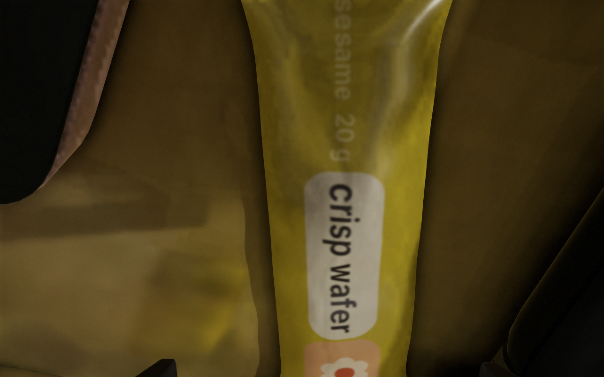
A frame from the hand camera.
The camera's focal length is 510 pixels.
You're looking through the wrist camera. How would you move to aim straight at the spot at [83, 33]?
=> left 0.050 metres, up 0.070 metres
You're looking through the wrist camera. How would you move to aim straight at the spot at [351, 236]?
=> right 0.008 metres, up 0.016 metres
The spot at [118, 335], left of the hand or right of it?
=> left
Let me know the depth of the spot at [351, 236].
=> approx. 0.139 metres
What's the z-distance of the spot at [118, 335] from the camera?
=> approx. 0.186 metres
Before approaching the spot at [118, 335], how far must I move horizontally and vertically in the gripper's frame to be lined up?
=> left 0.074 metres, down 0.039 metres
